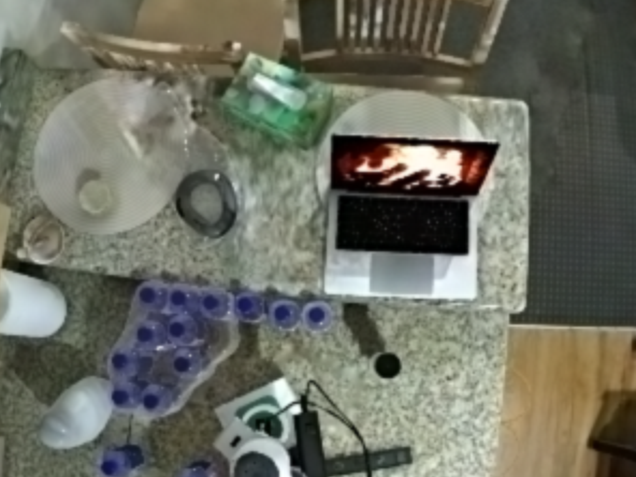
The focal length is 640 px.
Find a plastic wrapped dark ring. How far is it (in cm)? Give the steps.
Pixel: (185, 183)
Opposite edges: (155, 182), (220, 143)
Apparent size = √((220 − 155)² + (182 − 143)²) = 76 px
Physical size ≈ 16.4 cm
Depth = focal length × physical size ÷ apparent size = 640 × 16.4 ÷ 76 = 138.1 cm
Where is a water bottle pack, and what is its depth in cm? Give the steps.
Pixel: (164, 372)
Opposite edges: (114, 343), (227, 356)
Apparent size = √((227 − 114)² + (356 − 343)²) = 114 px
Physical size ≈ 23.3 cm
Depth = focal length × physical size ÷ apparent size = 640 × 23.3 ÷ 114 = 130.8 cm
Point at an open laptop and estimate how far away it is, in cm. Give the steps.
Pixel: (413, 183)
Opposite edges: (329, 213), (476, 220)
Apparent size = √((476 − 329)² + (220 − 213)²) = 147 px
Physical size ≈ 31.0 cm
Depth = focal length × physical size ÷ apparent size = 640 × 31.0 ÷ 147 = 135.0 cm
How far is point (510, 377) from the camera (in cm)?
209.3
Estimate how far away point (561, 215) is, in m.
2.246
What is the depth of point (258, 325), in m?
1.392
